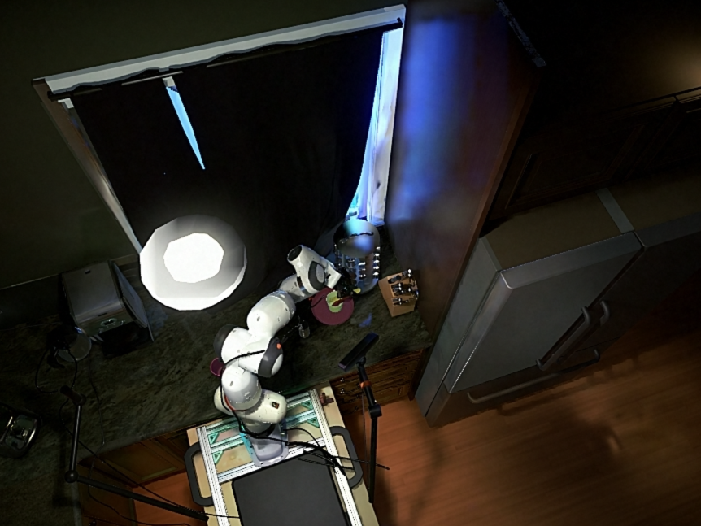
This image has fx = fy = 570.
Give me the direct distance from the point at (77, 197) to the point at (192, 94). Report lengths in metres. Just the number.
0.61
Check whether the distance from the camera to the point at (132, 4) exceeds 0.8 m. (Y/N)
Y
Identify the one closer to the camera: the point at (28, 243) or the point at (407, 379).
point at (28, 243)
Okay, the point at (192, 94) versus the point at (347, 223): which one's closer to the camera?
point at (192, 94)
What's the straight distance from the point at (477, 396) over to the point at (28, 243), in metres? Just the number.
2.05
